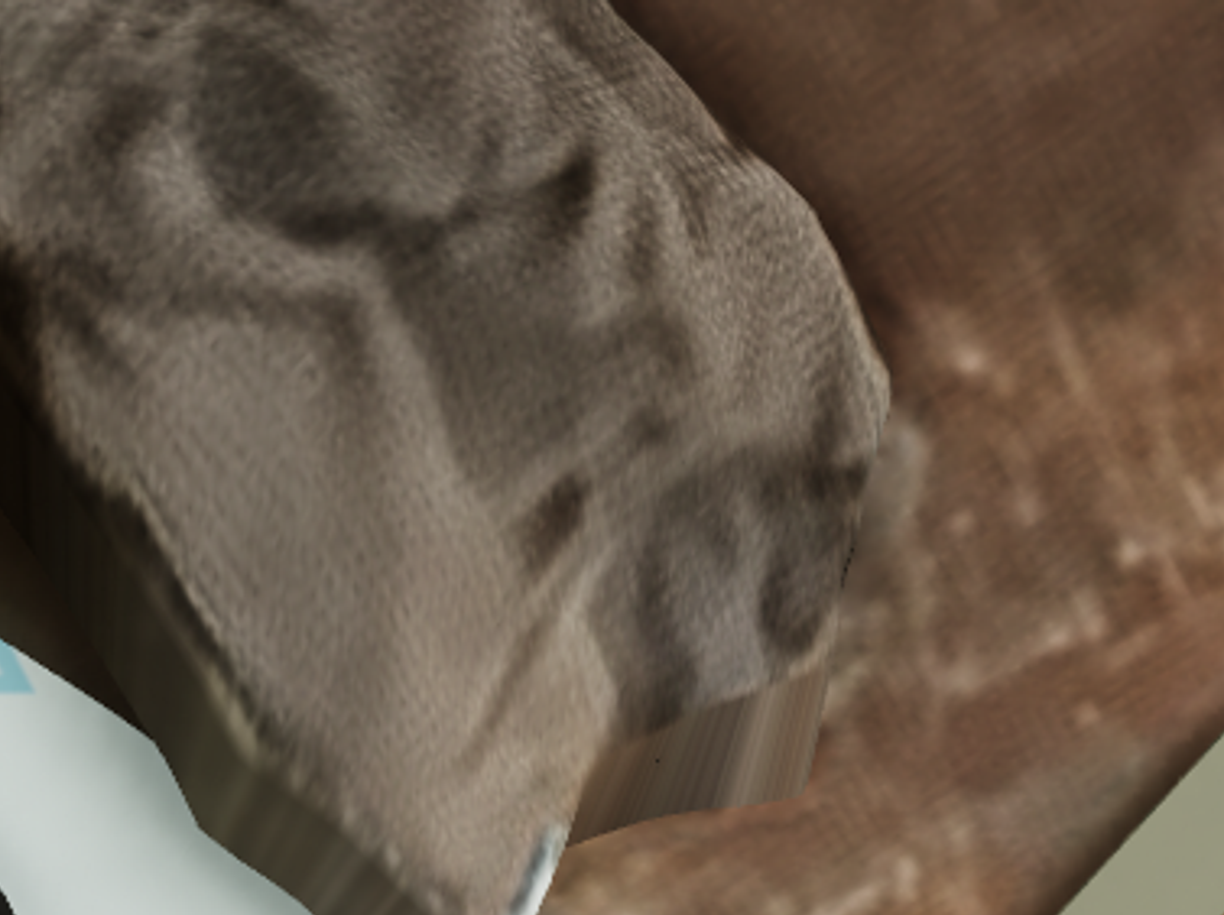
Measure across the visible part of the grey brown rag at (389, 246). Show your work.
Actual size ~ 10.4 cm
Edges: (26, 543), (642, 40)
Apparent size = sqrt((642 - 26)**2 + (543 - 40)**2) = 795 px
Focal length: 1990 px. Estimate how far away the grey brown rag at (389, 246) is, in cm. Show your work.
Distance from the camera = focal length * actual size / apparent size = 1990 * 10.4 / 795 = 26.0 cm
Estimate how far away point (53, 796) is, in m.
0.297
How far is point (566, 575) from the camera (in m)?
0.269
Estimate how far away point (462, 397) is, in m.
0.247
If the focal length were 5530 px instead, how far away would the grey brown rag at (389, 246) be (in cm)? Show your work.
Distance from the camera = focal length * actual size / apparent size = 5530 * 10.4 / 795 = 72.3 cm
